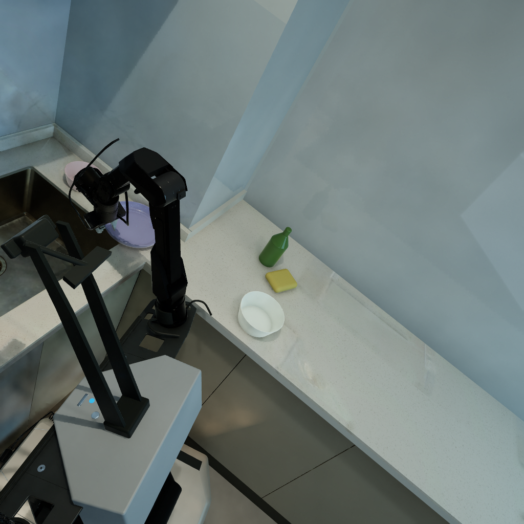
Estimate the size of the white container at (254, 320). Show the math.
Actual size ≈ 15.7 cm
Opposite edges: (248, 292), (269, 334)
Size in the image = √((269 - 248)² + (334 - 292)²) = 47 px
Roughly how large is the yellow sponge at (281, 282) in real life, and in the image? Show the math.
Actual size ≈ 8.4 cm
Opposite edges: (278, 270), (284, 291)
Size in the image = √((284 - 278)² + (291 - 270)²) = 22 px
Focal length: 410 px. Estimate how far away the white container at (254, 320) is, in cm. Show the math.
Distance = focal length × actual size / size in the image = 410 × 15.7 / 47 = 137.0 cm
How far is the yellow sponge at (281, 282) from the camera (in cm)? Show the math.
Distance = focal length × actual size / size in the image = 410 × 8.4 / 22 = 156.5 cm
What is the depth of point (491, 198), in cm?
130.9
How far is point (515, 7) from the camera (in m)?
1.07
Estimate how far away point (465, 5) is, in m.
1.11
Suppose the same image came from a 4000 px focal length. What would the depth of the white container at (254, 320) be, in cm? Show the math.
Distance = focal length × actual size / size in the image = 4000 × 15.7 / 47 = 1336.2 cm
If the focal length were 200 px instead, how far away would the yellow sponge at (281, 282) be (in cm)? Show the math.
Distance = focal length × actual size / size in the image = 200 × 8.4 / 22 = 76.4 cm
